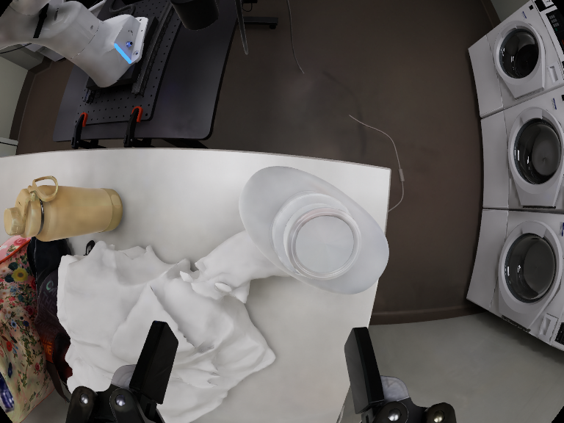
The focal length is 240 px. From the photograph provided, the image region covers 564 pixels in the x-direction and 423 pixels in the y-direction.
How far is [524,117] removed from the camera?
2.601ft

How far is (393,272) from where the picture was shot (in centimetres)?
136.9

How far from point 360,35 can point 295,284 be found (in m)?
1.735

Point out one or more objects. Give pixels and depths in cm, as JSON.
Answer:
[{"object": "yellow water bottle", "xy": [57, 202], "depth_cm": 24.4}]

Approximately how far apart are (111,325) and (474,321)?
1.913 m

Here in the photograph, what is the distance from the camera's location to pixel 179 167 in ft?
1.396

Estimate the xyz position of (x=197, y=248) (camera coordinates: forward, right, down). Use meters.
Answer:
(0.432, -0.164, 0.072)

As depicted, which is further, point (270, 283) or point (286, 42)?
point (286, 42)

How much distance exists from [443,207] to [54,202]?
1.823 meters

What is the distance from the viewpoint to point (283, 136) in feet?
4.382

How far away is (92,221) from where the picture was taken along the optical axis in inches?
13.01

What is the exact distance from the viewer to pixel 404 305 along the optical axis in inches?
54.29

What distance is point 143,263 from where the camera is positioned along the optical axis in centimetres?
37.3

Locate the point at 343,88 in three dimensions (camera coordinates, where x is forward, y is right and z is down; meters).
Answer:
(1.322, 0.388, -0.779)

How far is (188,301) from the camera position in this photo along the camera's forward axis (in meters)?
0.305

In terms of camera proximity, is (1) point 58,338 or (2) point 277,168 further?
(1) point 58,338

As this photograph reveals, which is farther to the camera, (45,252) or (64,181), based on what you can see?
(64,181)

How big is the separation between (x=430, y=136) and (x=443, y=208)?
495 millimetres
